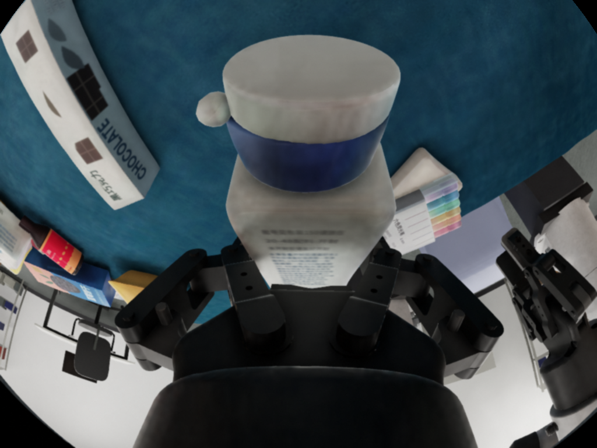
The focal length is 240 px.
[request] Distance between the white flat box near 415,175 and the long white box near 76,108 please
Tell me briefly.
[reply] Roughly 12.0 inches.
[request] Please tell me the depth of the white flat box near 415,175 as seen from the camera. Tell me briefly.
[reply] 8.6 inches, roughly.
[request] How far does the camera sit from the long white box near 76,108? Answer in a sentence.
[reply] That's 4.5 inches.
